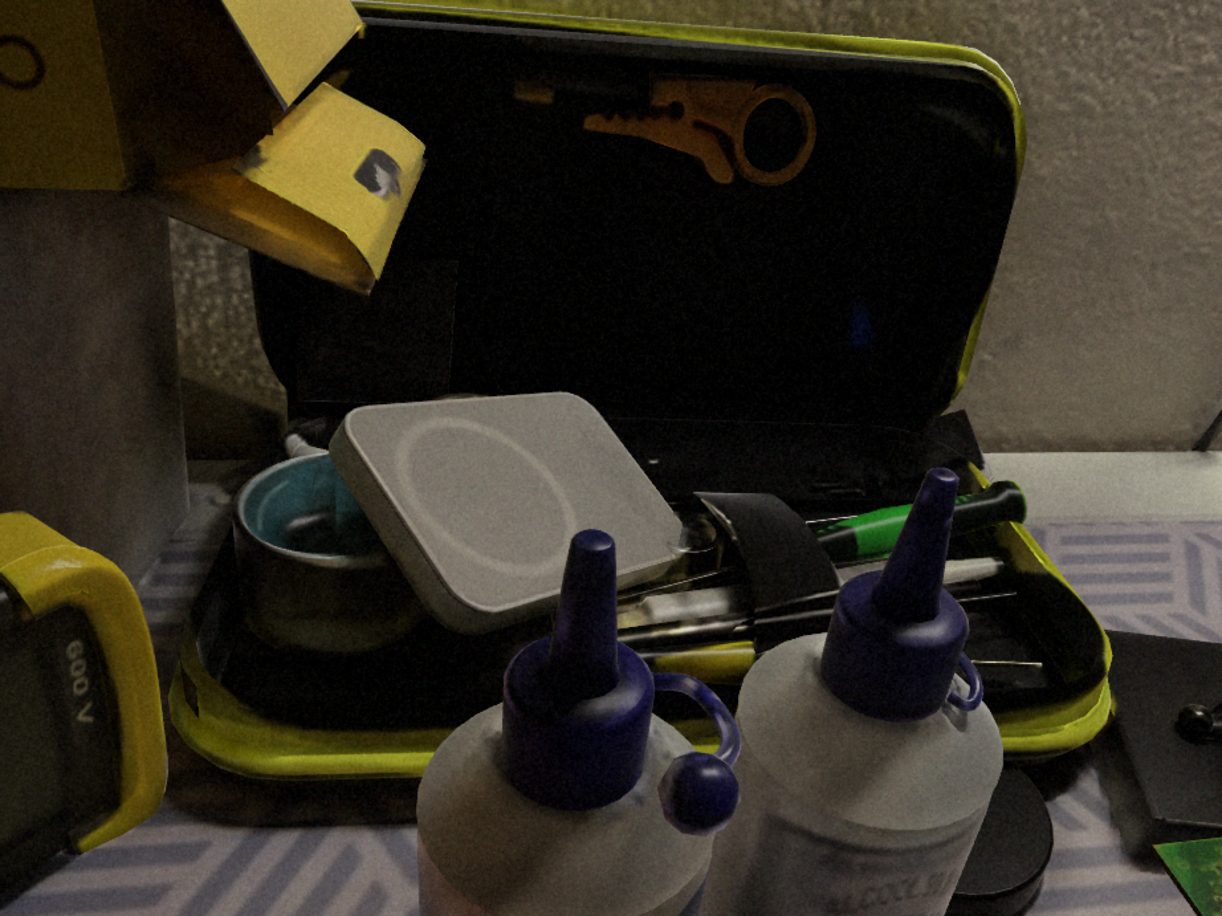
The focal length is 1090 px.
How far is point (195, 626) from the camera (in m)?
0.28
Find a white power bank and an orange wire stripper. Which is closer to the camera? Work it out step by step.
White power bank: pixel (445, 464), depth ≈ 30.8 cm
Orange wire stripper: pixel (708, 133), depth ≈ 35.9 cm
Compare the depths: 30.8 < 35.9
Closer: white power bank
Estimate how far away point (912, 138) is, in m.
0.39
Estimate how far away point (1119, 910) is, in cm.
28.0
